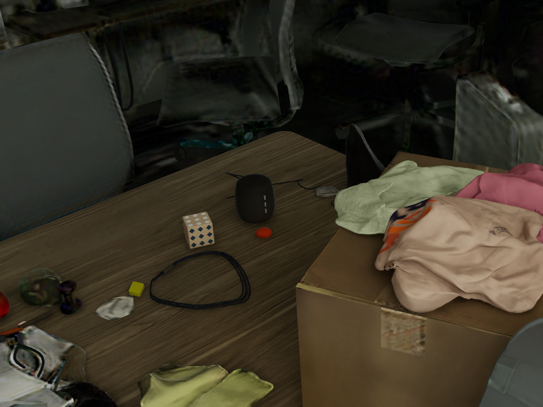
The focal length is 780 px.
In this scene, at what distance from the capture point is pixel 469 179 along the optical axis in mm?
1338

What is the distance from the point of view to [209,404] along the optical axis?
123.2 centimetres

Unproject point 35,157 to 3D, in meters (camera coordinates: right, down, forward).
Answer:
(-0.623, -0.122, 2.081)

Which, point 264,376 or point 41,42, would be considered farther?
point 41,42

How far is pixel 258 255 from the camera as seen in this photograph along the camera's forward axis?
5.526 feet

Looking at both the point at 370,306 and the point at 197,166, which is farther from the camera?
the point at 197,166

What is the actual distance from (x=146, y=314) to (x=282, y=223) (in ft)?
1.361

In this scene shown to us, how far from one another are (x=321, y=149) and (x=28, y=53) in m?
0.818

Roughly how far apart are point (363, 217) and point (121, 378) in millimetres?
511

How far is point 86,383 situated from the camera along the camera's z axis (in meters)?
1.335

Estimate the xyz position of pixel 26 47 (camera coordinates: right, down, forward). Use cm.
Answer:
(-64.9, -41.4, 208.9)

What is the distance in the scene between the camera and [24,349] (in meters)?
1.455

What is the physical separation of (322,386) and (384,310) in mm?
201

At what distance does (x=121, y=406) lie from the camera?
1314 millimetres

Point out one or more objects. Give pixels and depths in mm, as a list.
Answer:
- coiled black cable (212,304): 1538 mm
- peach clothes (520,271): 1095 mm

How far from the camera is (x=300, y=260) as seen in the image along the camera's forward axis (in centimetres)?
165.9

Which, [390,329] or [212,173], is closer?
[390,329]

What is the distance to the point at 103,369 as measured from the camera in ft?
4.588
